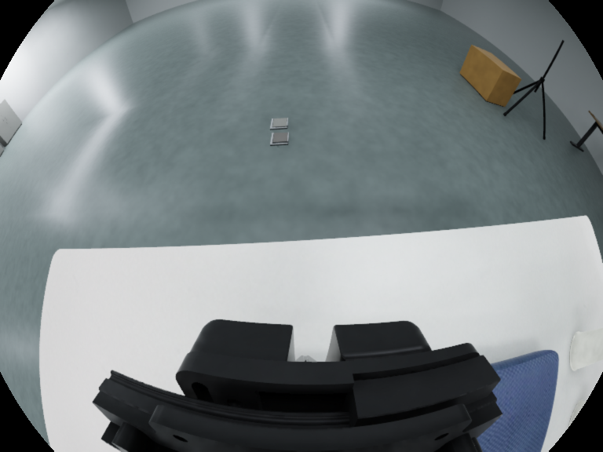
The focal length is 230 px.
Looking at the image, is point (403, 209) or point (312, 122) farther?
point (312, 122)

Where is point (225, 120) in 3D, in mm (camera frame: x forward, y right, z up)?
(1452, -534, 745)

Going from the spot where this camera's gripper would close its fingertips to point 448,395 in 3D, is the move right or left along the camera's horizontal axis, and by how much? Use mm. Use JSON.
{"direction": "right", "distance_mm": 22}

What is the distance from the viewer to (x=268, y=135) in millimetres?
1364

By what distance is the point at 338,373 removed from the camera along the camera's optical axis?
0.032 meters

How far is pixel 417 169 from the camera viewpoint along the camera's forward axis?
124.7 cm

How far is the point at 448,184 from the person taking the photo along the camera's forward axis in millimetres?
1201

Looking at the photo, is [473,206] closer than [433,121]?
Yes

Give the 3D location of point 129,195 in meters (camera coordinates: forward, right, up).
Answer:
(1.189, -1.109, 0.195)

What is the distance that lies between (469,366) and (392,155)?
143.7 cm

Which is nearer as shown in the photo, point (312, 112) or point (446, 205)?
point (446, 205)

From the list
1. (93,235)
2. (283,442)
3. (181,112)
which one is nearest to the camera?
(283,442)

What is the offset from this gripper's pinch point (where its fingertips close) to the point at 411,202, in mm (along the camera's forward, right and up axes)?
(1005, 588, 220)

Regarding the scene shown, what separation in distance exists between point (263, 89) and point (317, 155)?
871 millimetres

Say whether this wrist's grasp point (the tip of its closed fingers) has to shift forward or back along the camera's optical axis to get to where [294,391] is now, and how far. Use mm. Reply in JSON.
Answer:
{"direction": "back", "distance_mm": 108}

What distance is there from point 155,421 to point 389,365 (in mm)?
39

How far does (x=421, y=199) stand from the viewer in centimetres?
115.1

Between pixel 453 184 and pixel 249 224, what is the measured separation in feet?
4.029

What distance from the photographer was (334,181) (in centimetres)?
119.8

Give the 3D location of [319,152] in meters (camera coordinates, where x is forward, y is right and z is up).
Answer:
(1.292, 0.103, 0.426)

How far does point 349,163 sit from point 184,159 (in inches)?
40.28

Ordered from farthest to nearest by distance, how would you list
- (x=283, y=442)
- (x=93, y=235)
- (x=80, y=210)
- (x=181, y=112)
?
(x=181, y=112), (x=80, y=210), (x=93, y=235), (x=283, y=442)

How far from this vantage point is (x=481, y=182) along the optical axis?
122.0 cm

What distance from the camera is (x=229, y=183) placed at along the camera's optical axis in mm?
1202

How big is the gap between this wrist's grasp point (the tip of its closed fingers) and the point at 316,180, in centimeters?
111.9

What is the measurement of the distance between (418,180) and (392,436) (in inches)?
54.97

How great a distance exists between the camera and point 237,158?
50.50 inches
